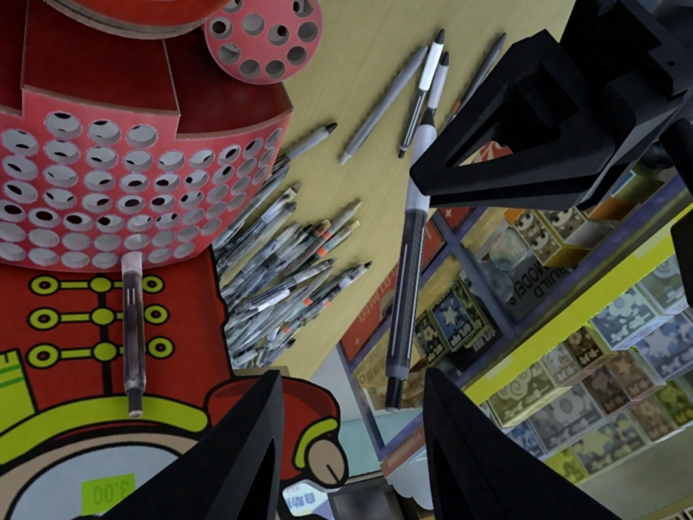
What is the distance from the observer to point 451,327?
1587mm

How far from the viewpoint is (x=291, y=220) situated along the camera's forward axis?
58.3cm

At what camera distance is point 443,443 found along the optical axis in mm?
93

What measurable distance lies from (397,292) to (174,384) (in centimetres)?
14.1

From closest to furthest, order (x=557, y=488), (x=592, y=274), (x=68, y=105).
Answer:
(x=557, y=488), (x=68, y=105), (x=592, y=274)

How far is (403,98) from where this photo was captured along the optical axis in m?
0.50

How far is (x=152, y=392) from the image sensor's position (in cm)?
26.5

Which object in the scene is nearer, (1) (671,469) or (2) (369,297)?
(2) (369,297)

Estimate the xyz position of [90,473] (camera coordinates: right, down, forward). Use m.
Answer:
(-0.115, 0.096, 0.229)

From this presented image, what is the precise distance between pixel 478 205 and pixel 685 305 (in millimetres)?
946

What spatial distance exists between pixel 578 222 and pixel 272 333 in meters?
0.85

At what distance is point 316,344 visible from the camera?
83.0cm

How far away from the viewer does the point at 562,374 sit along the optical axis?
1.11 m

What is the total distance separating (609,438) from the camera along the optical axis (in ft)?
4.04

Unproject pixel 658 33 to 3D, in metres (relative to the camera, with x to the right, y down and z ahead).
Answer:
(0.119, -0.086, 0.189)

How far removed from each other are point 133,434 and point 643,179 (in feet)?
3.89

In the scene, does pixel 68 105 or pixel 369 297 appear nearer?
pixel 68 105
